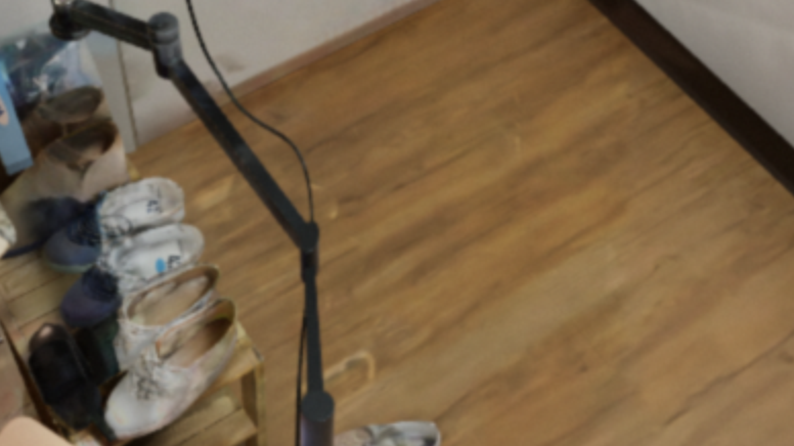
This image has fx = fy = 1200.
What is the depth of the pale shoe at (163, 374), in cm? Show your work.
Actual size ≈ 23.7 cm
Opposite edges: (108, 427), (237, 306)
Size in the image = √((237 − 108)² + (427 − 306)²) = 177 px
Distance from the camera = focal length × actual size / size in the image = 1200 × 23.7 / 177 = 160.7 cm
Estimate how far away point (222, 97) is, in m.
2.479
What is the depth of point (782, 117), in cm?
235.5
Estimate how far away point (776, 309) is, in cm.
225.2
